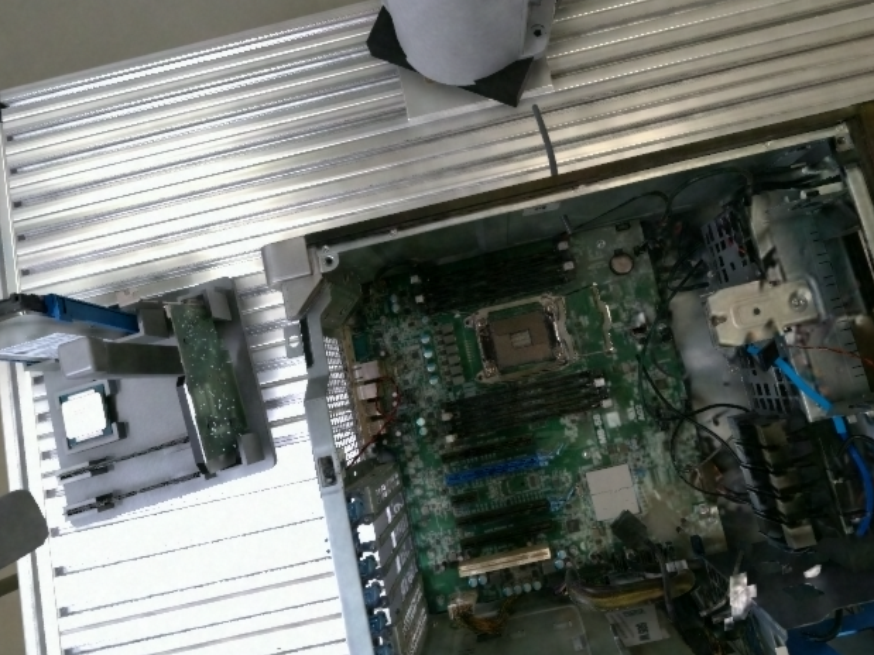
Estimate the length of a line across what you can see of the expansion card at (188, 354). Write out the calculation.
True size ≈ 15.4 cm
Edges: (163, 302), (235, 451)
Size in the image = √((235 − 163)² + (451 − 302)²) = 165 px
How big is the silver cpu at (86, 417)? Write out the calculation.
True size ≈ 5.1 cm
Edges: (81, 391), (91, 440)
Size in the image = √((91 − 81)² + (440 − 391)²) = 50 px
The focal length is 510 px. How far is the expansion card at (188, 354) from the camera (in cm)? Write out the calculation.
Depth = focal length × true size ÷ size in the image = 510 × 15.4 ÷ 165 = 47.6 cm
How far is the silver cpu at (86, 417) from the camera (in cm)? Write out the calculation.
Depth = focal length × true size ÷ size in the image = 510 × 5.1 ÷ 50 = 52.0 cm
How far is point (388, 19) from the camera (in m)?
0.538
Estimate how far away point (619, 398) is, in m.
0.496
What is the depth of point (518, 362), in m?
0.503
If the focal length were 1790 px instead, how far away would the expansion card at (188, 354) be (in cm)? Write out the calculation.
Depth = focal length × true size ÷ size in the image = 1790 × 15.4 ÷ 165 = 167.1 cm
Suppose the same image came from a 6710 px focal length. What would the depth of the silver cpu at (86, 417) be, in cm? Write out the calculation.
Depth = focal length × true size ÷ size in the image = 6710 × 5.1 ÷ 50 = 684.4 cm
